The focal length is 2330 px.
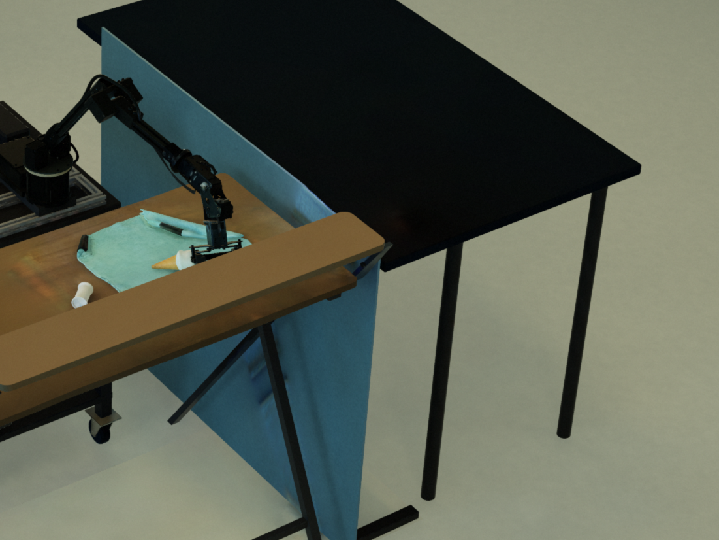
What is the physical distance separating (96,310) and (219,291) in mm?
222

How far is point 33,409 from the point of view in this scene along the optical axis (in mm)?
4031

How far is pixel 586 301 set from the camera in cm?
499.2

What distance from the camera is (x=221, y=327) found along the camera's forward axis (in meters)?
4.252

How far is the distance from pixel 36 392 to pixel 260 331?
0.708 meters

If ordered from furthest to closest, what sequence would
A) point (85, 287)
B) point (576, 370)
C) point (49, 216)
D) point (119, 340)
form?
point (576, 370)
point (49, 216)
point (85, 287)
point (119, 340)

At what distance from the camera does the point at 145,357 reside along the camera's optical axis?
4.165 meters

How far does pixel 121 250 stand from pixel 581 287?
107.7 cm

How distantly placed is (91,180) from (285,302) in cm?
65.6

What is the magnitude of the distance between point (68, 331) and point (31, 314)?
0.270m

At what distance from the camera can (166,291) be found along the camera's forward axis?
13.495ft

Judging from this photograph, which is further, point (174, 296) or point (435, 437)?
point (435, 437)

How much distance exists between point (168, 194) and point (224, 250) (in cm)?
22.2

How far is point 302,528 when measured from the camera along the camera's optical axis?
4.745 metres

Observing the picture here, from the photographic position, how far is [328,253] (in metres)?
4.245

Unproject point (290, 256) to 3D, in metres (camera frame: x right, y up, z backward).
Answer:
(-0.124, 0.024, -4.229)

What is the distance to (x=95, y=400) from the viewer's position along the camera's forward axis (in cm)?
497.9

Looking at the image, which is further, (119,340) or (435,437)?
(435,437)

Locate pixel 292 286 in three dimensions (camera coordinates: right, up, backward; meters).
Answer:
(-0.125, -0.030, -4.375)

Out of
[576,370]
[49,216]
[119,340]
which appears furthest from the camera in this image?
[576,370]

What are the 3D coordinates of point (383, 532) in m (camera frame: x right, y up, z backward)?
(0.051, -0.550, -4.899)

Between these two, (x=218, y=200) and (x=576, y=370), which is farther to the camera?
(x=576, y=370)

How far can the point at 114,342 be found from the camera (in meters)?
3.982
